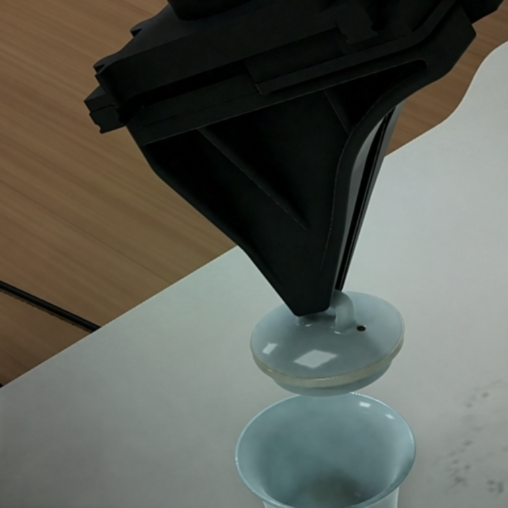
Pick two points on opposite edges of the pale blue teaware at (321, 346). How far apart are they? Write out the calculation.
Physical size ≈ 4.6 cm
Opposite edges: (256, 364), (404, 324)
Size in the image = sqrt((404 - 256)^2 + (364 - 324)^2) = 153 px
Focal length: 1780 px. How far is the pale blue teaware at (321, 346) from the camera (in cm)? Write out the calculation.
Distance from the camera = focal length * physical size / size in the image = 1780 * 4.6 / 153 = 53.5 cm
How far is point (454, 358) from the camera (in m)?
0.654
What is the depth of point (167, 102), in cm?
46.7
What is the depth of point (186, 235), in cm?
205.8
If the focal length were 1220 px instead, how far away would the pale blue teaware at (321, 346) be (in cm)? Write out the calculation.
Distance from the camera = focal length * physical size / size in the image = 1220 * 4.6 / 153 = 36.7 cm
